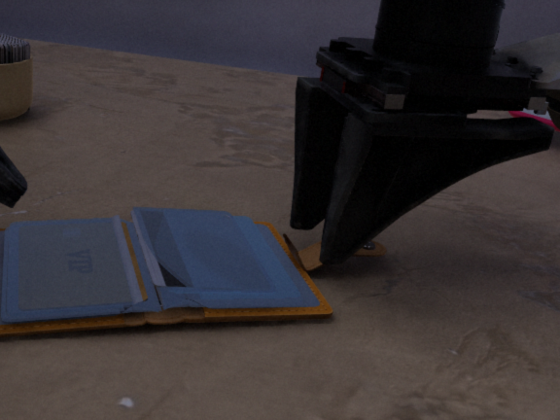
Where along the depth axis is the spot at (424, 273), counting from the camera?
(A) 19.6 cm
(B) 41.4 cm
(B) 41.4 cm
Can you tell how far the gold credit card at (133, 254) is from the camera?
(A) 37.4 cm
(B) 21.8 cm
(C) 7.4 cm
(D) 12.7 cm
(A) 37.4 cm
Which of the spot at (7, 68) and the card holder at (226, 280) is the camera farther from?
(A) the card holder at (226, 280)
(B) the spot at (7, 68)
(B) the spot at (7, 68)
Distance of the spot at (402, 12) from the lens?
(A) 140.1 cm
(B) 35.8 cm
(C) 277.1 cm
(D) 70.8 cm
(B) 35.8 cm
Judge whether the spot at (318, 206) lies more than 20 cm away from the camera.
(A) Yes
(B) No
(A) Yes
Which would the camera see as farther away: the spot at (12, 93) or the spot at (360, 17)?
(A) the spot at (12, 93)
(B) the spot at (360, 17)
(B) the spot at (360, 17)
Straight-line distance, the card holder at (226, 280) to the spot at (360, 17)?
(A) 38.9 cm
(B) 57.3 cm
(B) 57.3 cm
